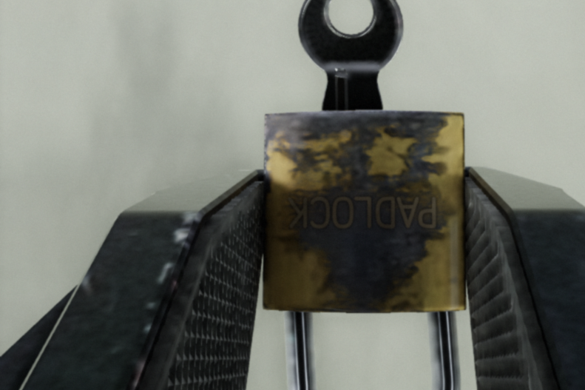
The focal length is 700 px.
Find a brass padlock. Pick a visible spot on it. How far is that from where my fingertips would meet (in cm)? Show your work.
Where the fingertips would meet: at (364, 184), depth ~ 9.1 cm
Brass padlock: at (369, 175), depth ~ 8.2 cm
Forward = object depth - fingertip depth = 8.2 - 9.1 = -0.9 cm
Right of the fingertips ~ 0.1 cm
Down from the fingertips ~ -0.2 cm
Total distance = sqrt(forward**2 + right**2 + down**2) = sqrt((-0.9)**2 + 0.1**2 + (-0.2)**2) = 0.9 cm
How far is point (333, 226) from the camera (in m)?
0.082
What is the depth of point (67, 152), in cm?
12.6
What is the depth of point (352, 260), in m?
0.082
